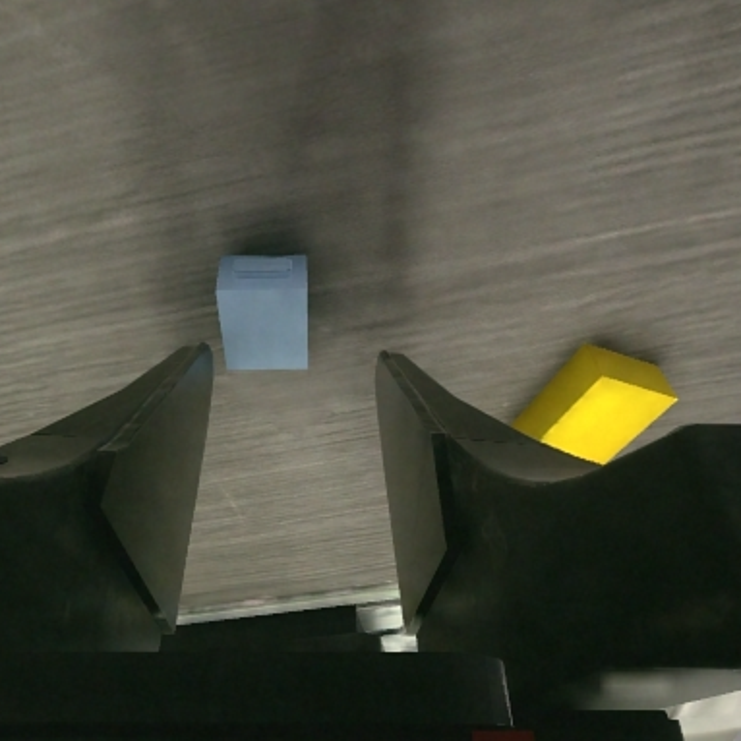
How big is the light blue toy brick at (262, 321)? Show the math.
Real size: about 2.8 cm
Edges: (262, 255), (262, 369)
Size in pixels = 369 - 255 = 114 px
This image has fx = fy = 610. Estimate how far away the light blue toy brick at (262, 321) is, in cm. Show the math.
Distance = focal length * real size / size in pixels = 610 * 2.8 / 114 = 15.0 cm
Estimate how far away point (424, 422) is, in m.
0.10
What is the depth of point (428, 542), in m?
0.10
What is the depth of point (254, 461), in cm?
19.8
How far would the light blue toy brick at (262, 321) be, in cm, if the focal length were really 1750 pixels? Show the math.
Distance = focal length * real size / size in pixels = 1750 * 2.8 / 114 = 43.0 cm
